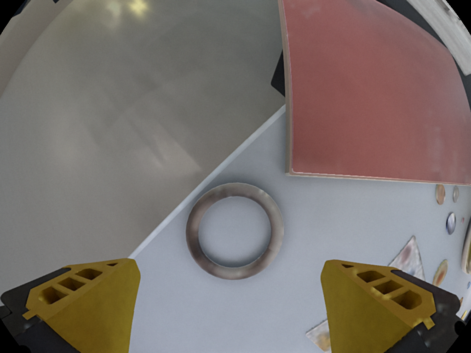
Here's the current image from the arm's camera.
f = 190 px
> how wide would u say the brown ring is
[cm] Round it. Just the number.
7
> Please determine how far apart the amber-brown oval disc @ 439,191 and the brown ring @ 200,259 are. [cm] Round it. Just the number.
28
